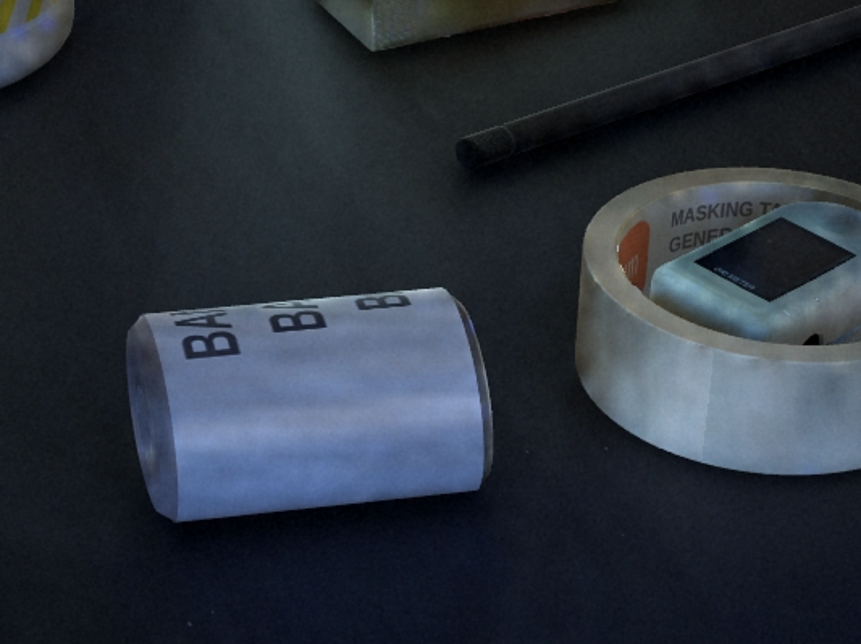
Input: Before I go further, how long is the bandage roll at pixel x=391, y=415 in inches? Reply in plain English.
Output: About 3.2 inches, I think.
Input: open gripper how much for the bandage roll at pixel x=391, y=415 in inches? Reply in plain English.
Output: Close to 1.8 inches.
